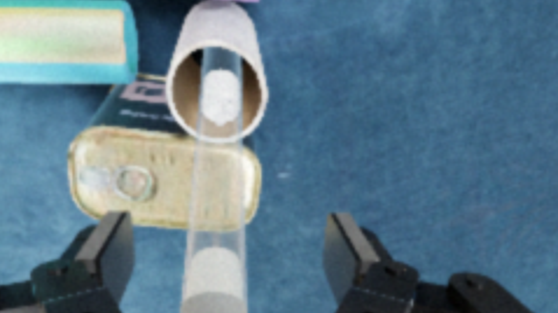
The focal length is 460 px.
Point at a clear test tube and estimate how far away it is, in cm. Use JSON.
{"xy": [218, 192], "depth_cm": 16.4}
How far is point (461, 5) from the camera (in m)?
0.279
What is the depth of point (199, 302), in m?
0.134
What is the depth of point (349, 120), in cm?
31.6
